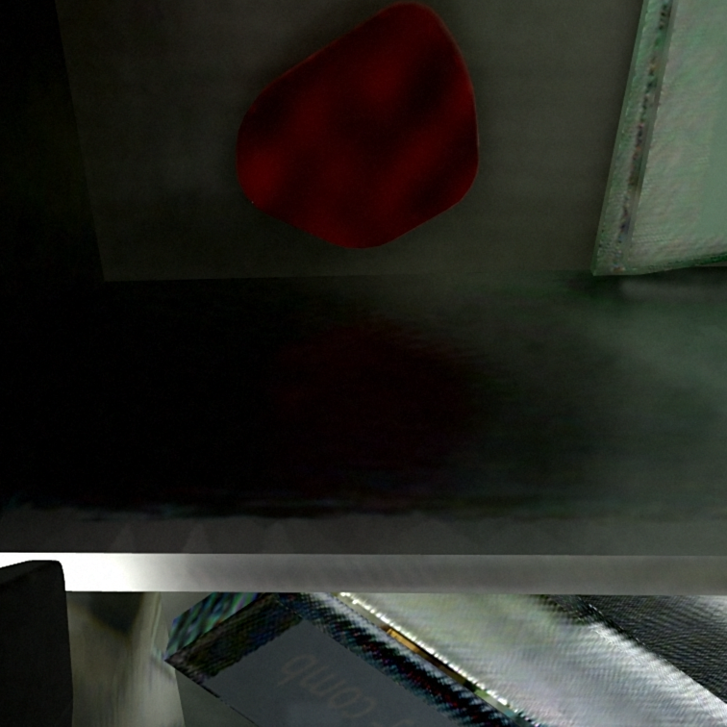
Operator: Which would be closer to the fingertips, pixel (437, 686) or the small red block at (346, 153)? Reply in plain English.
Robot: Of pixel (437, 686) and the small red block at (346, 153), the one closer to the gripper's fingertips is the small red block at (346, 153).
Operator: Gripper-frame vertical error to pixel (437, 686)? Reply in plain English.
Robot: For the arm to point straight at pixel (437, 686), its up/down shift in gripper coordinates is 3.5 inches down.
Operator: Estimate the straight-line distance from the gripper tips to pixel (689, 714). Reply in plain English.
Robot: Straight-line range from the fingertips to pixel (689, 714): 7.1 inches.
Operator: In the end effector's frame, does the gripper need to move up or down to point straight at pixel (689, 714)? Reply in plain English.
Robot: To aim directly at pixel (689, 714), the end effector must shift, in its own frame, down.
